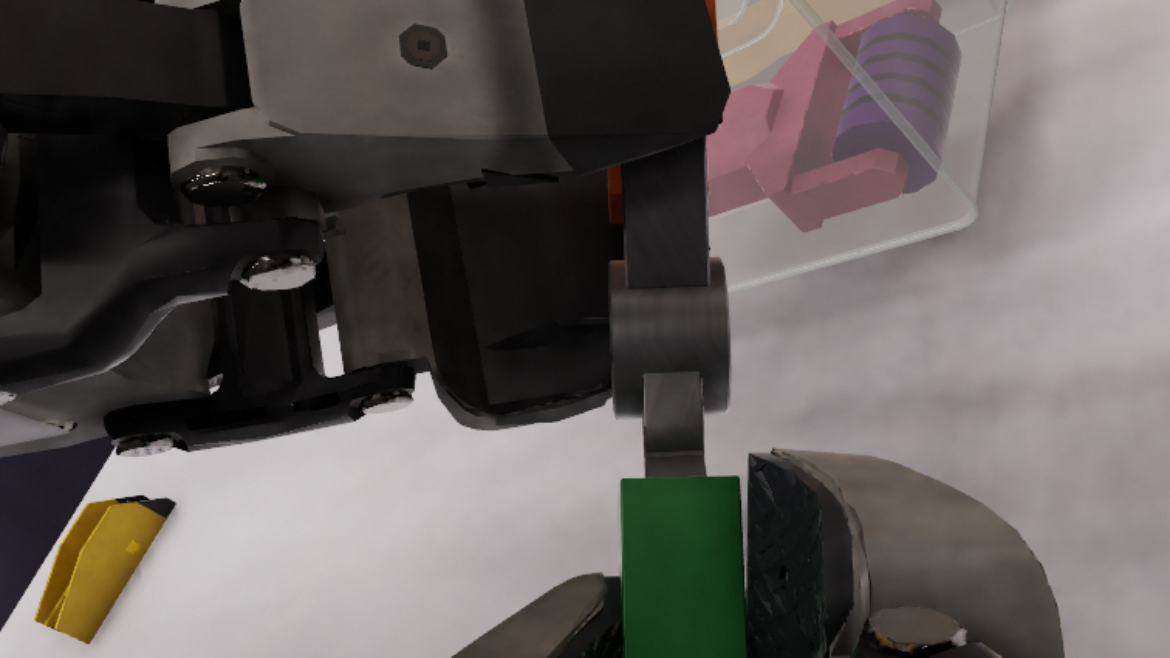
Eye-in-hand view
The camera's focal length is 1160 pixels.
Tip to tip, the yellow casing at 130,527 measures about 6.8 centimeters.
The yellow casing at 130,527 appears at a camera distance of 48.2 centimeters.
